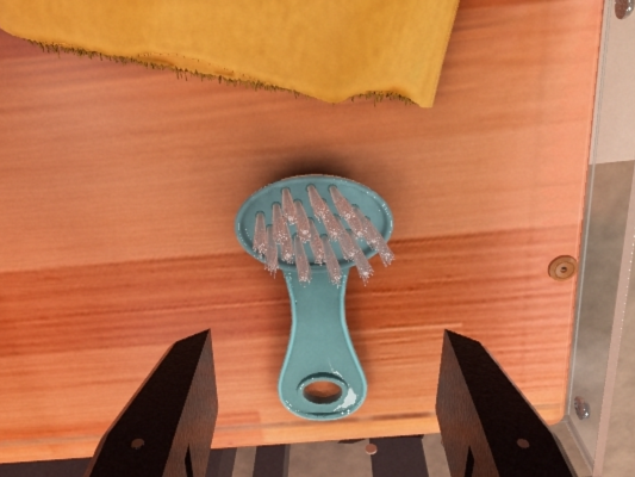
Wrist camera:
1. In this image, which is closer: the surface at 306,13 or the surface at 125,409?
the surface at 125,409
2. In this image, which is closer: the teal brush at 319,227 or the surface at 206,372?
the surface at 206,372
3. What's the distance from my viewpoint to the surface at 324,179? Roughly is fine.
6 inches
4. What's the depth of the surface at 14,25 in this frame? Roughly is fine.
6 inches
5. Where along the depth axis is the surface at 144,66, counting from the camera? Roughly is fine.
6 inches
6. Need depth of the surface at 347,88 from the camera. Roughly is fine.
6 inches
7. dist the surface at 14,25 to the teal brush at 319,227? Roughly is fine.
4 inches
